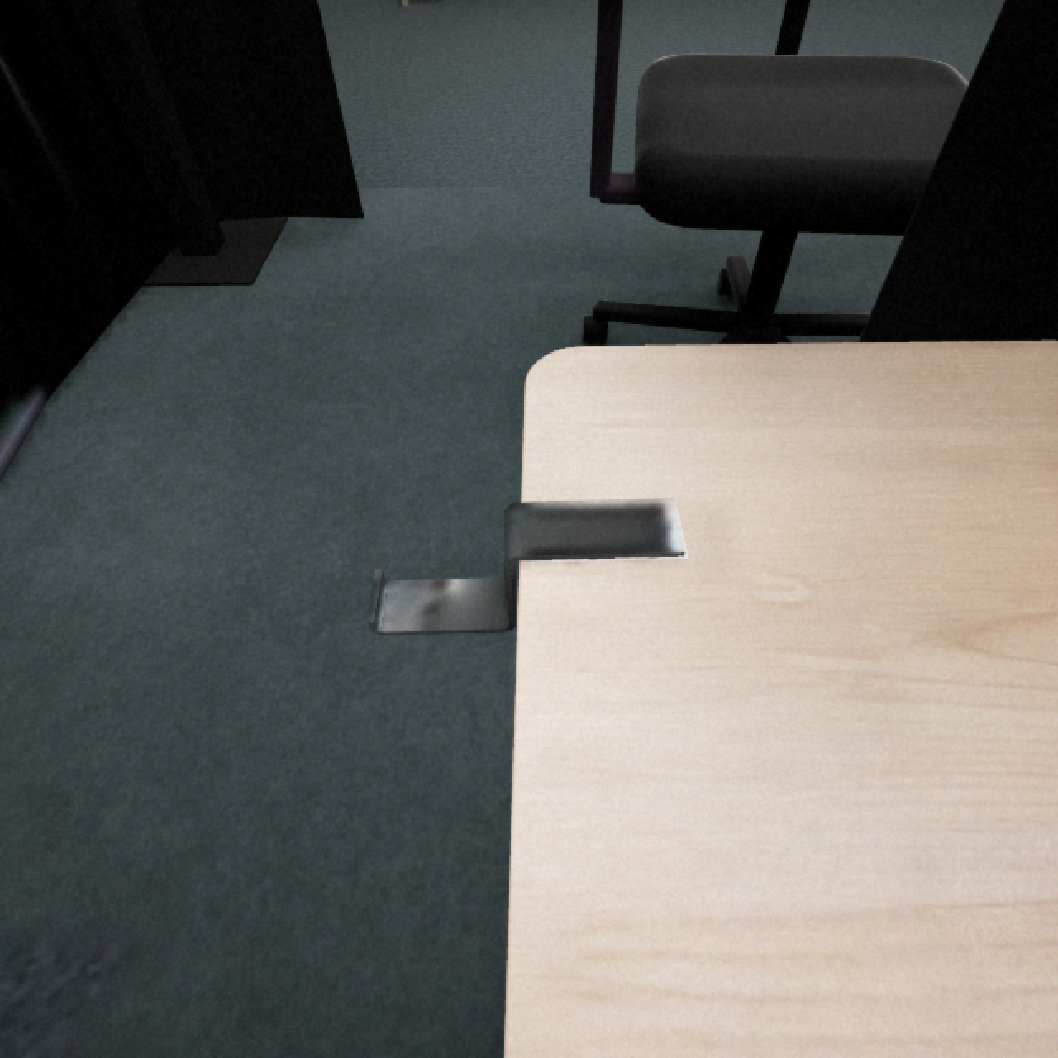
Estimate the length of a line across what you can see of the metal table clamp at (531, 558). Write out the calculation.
Physical span ≈ 9.7 cm
Endpoints: (369, 624), (675, 501)
Span in pixels = sqrt((675 - 369)^2 + (624 - 501)^2) = 330 px
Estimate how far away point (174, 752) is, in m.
0.78
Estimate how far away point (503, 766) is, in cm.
75.9
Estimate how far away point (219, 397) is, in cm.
120.7
